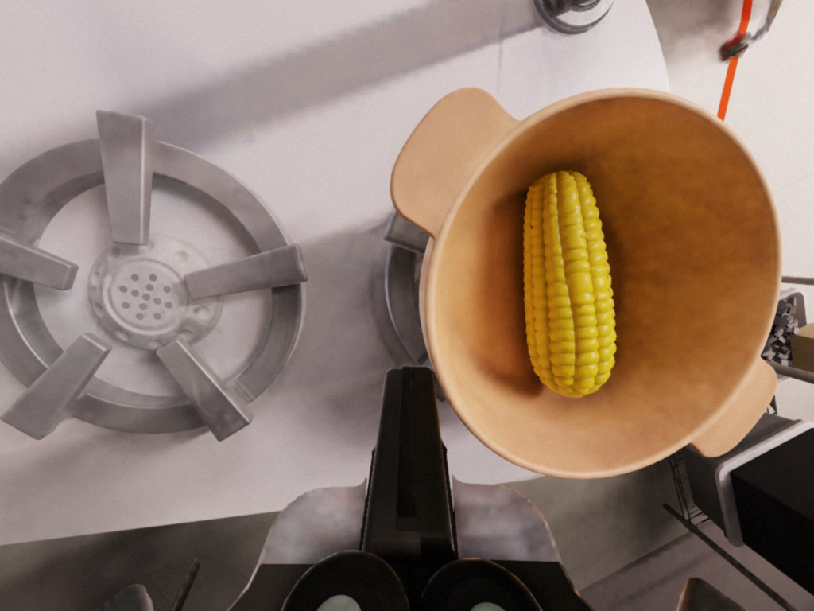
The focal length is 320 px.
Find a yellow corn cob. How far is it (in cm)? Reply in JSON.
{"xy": [559, 250], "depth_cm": 11.5}
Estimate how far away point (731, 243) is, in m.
0.11
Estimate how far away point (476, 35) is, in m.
0.15
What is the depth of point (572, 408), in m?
0.14
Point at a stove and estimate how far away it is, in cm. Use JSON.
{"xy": [141, 287], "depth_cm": 14.1}
